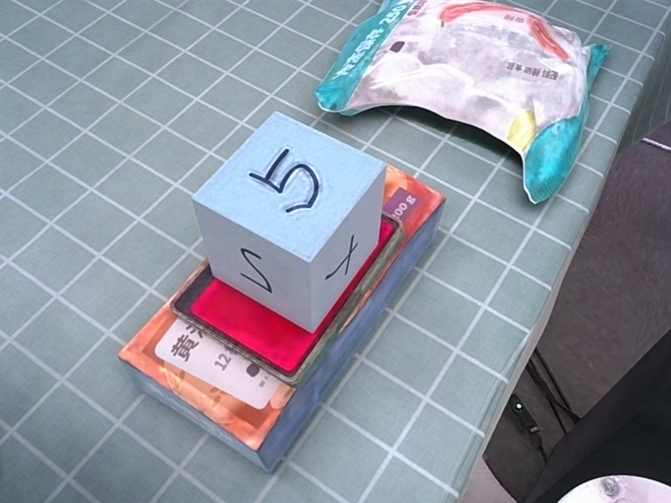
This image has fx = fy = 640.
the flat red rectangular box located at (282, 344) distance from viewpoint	0.340m
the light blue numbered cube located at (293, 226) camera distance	0.295m
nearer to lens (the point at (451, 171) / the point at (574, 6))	The point at (451, 171)
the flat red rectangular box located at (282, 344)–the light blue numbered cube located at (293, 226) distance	0.076m
